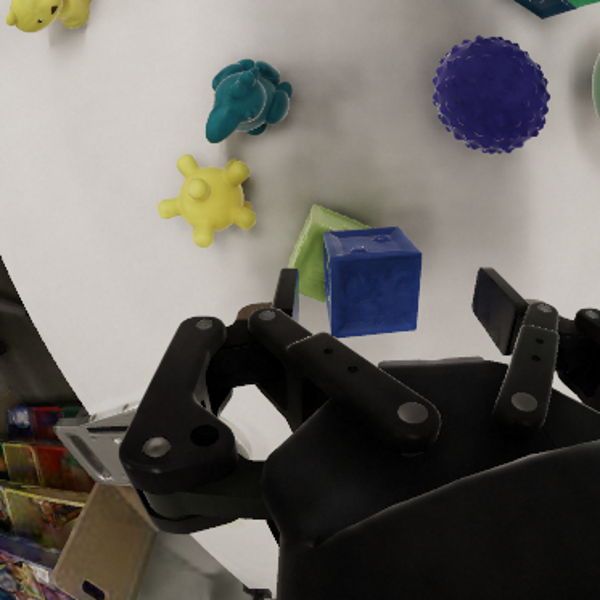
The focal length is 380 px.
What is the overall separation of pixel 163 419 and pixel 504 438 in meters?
0.071

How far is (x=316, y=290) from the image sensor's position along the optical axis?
280 millimetres

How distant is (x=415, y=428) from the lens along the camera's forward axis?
0.066m

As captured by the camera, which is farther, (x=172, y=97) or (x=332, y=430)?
(x=172, y=97)

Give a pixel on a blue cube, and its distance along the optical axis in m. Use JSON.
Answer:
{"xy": [354, 279], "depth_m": 0.218}

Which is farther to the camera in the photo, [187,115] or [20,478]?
[20,478]

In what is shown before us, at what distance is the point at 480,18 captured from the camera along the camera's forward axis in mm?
221

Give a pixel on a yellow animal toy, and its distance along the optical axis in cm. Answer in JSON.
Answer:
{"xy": [41, 4], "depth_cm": 16.9}

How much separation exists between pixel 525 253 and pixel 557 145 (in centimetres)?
10.5

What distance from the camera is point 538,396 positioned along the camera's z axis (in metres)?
0.070

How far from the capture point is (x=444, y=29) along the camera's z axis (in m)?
0.229

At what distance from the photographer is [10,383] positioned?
4.336 ft

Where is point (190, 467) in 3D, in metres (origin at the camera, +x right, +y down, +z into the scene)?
(-0.020, 0.032, 0.066)

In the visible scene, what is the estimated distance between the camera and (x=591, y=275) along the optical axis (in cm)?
31.9

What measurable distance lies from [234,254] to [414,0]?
0.261 metres

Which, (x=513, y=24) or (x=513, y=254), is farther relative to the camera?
(x=513, y=254)

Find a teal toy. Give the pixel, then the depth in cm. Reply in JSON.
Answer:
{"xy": [238, 92], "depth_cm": 20.2}

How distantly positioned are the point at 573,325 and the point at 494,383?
5.4cm

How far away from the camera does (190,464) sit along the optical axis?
6.6 centimetres

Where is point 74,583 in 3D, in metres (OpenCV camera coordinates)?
(-0.495, 0.646, 0.589)
